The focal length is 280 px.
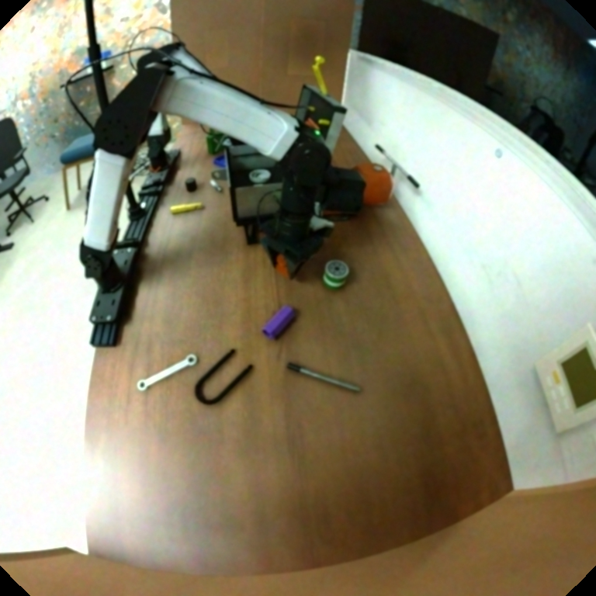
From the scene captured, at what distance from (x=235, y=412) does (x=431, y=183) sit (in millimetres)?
678

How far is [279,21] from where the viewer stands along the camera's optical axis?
763 mm

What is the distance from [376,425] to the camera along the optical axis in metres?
0.42

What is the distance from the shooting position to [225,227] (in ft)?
2.18

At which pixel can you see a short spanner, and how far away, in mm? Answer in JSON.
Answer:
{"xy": [175, 368], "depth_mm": 444}

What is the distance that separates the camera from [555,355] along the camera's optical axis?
28.8 centimetres

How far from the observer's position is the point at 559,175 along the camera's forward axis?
0.25m

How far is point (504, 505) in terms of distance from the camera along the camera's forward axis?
281 mm

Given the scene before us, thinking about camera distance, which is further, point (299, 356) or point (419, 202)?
point (419, 202)

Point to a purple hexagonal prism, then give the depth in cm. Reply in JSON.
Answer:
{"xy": [271, 329], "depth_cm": 48.3}

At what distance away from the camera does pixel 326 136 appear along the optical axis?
0.46 metres

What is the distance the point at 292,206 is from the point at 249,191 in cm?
17.3

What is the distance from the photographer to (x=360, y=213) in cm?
73.4

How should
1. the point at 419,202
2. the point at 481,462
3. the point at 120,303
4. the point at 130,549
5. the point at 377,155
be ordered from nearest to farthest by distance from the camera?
the point at 130,549
the point at 481,462
the point at 120,303
the point at 419,202
the point at 377,155

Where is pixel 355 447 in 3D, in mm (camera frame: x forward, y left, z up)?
(394, -92, -241)

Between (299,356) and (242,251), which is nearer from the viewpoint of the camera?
(299,356)

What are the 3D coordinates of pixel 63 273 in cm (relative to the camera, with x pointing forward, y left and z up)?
(146.7, 168.0, 17.5)

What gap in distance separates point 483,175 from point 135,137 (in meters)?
0.59

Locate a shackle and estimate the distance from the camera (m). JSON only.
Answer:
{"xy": [197, 384], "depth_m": 0.429}

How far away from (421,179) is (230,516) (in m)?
0.85

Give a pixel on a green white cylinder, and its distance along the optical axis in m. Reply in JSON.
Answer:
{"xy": [334, 278], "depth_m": 0.540}
